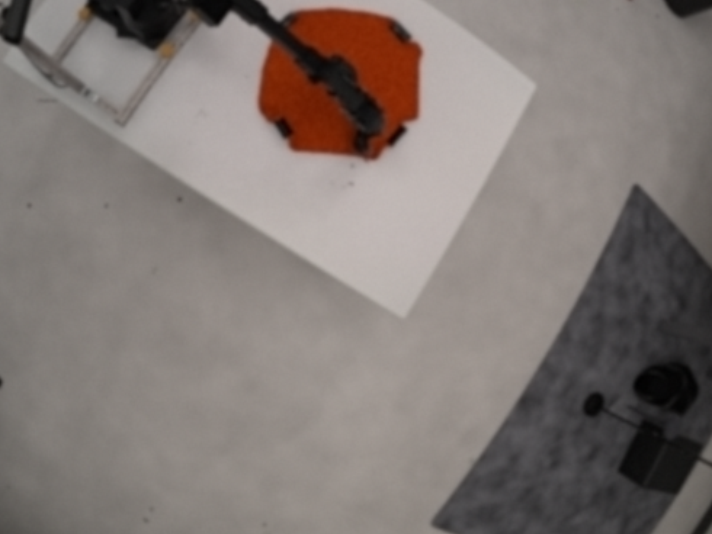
Prompt: Camera distance of the stand pole at x=593, y=408?
A. 6.0 ft
B. 11.7 ft
Response: A

Prompt: I'm trying to figure out if point x=154, y=199 or the dark bag at x=674, y=382 is closer to the camera. Which?
A. the dark bag at x=674, y=382
B. point x=154, y=199
Response: B

Prompt: Is point x=7, y=190 at less than 2.1 ft from the camera?
A. No
B. Yes
Response: A

